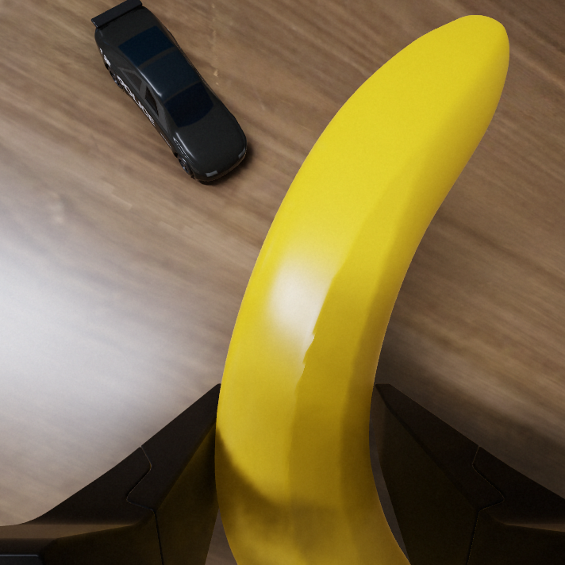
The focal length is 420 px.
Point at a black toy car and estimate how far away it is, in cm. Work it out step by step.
Location: (148, 81)
Edge pixels: (141, 110), (195, 68)
Span in the image = √((195 - 141)² + (110 - 68)²) = 68 px
Real span ≈ 2.8 cm
Depth = focal length × real span / span in the image = 420 × 2.8 / 68 = 17.3 cm
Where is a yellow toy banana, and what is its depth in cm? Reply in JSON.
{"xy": [336, 213], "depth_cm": 8.5}
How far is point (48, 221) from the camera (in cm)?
16.6
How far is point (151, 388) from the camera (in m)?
0.167
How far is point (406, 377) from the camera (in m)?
0.189
